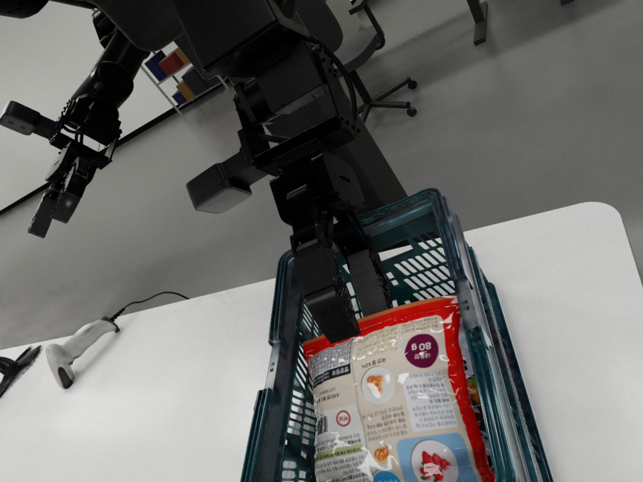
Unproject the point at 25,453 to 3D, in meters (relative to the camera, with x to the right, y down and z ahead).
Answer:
(-0.575, 0.414, 0.884)

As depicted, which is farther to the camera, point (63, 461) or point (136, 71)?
point (136, 71)

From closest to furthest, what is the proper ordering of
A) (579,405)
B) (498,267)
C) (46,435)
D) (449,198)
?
(579,405)
(498,267)
(46,435)
(449,198)

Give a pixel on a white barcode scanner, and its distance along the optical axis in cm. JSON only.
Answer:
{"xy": [62, 353], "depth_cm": 96.3}

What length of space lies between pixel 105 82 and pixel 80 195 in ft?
0.861

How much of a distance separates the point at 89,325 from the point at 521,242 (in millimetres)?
895

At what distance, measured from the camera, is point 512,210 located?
1701 millimetres

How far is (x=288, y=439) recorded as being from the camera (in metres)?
0.405

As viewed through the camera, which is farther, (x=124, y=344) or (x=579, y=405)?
(x=124, y=344)

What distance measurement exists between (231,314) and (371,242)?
0.451 m

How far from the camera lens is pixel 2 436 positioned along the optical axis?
0.990 metres

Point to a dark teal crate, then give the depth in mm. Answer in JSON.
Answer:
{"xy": [503, 405], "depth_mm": 307}

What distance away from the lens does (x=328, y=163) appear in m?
0.379

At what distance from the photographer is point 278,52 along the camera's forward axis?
409 millimetres

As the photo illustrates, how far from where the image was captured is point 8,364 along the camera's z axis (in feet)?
4.212

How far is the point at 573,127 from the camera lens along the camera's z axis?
1831mm

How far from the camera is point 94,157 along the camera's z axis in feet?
2.705

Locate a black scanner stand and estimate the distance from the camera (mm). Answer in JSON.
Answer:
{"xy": [14, 372], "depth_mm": 1290}

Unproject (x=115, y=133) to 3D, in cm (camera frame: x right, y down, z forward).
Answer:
(-39.3, -20.6, 86.9)

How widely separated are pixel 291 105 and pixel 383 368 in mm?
254
